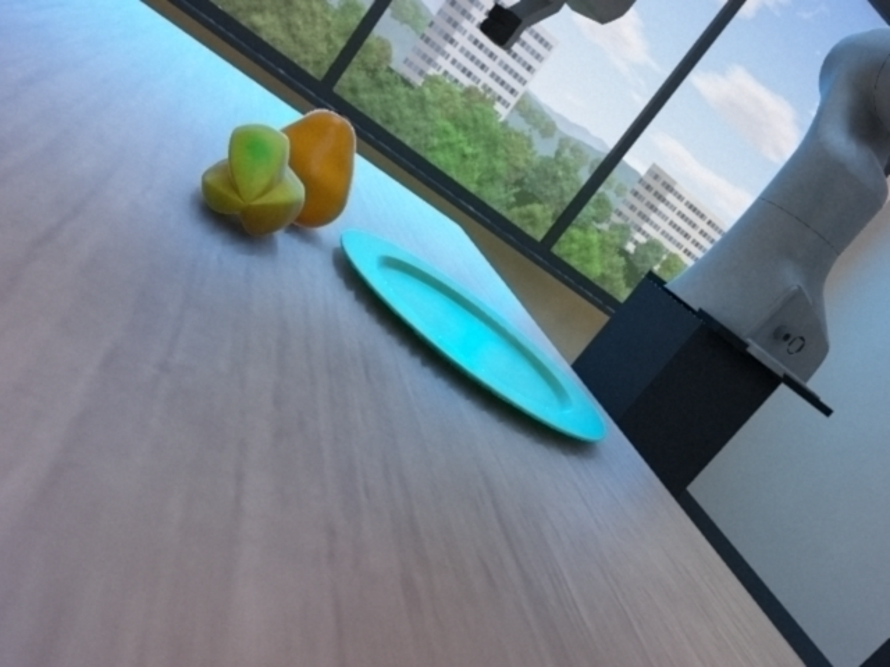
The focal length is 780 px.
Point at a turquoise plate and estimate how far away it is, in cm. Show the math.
Position in the image: (474, 355)
Edges: (342, 232), (601, 440)
Size in pixels = √((601 - 342)² + (440 - 232)²) = 332 px
Physical size ≈ 23.7 cm
Depth = focal length × physical size / size in pixels = 780 × 23.7 / 332 = 55.7 cm
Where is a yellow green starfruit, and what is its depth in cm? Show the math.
Position in the image: (255, 161)
Edges: (228, 157), (301, 208)
Size in pixels = √((301 - 228)² + (208 - 157)²) = 89 px
Physical size ≈ 5.3 cm
Depth = focal length × physical size / size in pixels = 780 × 5.3 / 89 = 46.4 cm
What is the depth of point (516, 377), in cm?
58.3
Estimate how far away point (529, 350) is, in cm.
66.6
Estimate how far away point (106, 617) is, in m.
0.164
